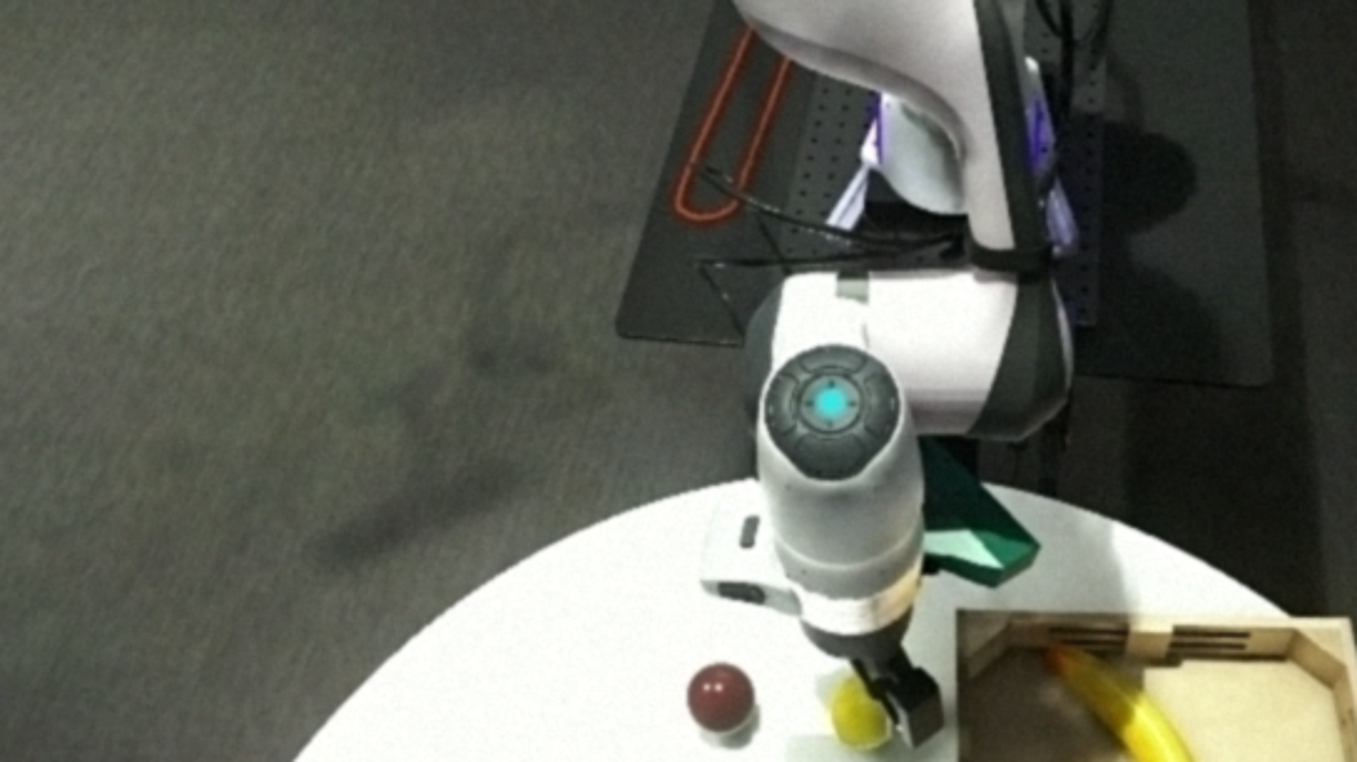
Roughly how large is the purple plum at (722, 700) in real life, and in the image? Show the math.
Physical span ≈ 5.1 cm
Edge pixels: (722, 663), (722, 733)
Span in the image = 733 - 663 = 70 px
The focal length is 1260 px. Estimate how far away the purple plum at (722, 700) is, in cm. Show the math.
Depth = focal length * physical span / span in the image = 1260 * 5.1 / 70 = 91.8 cm
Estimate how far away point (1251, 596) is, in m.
0.98
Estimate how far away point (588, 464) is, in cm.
204.1
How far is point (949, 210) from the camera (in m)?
1.17
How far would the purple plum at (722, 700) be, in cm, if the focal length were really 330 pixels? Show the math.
Depth = focal length * physical span / span in the image = 330 * 5.1 / 70 = 24.0 cm
